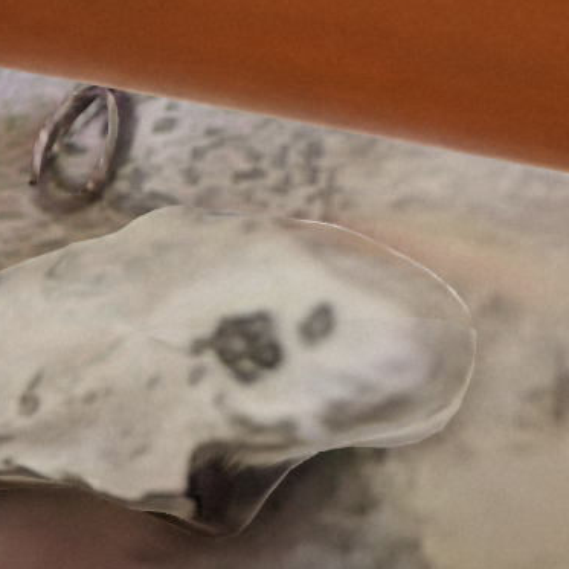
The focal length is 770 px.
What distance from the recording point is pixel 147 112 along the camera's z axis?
411mm

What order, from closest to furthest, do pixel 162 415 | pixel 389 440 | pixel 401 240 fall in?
pixel 162 415, pixel 389 440, pixel 401 240

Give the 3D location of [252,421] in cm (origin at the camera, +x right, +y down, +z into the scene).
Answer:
(-1.2, 4.7, 27.1)

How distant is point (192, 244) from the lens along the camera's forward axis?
306mm

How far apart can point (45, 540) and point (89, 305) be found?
0.116 metres

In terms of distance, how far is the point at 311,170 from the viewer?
38.5cm

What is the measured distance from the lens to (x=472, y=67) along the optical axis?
0.327 feet

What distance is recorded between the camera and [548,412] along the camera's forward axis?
33.4 cm

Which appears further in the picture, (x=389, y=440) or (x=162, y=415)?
(x=389, y=440)

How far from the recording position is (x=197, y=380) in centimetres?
28.0

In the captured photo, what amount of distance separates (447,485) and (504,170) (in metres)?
0.146

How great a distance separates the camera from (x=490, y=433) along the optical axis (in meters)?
0.334

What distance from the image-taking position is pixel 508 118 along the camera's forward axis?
0.351ft

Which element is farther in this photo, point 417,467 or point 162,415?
point 417,467

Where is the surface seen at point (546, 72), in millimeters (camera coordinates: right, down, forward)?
(32, -26, 98)

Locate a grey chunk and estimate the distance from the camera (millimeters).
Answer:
(49, 385), 289 millimeters

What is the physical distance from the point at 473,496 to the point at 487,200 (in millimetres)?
131

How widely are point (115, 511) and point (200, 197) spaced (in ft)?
0.507
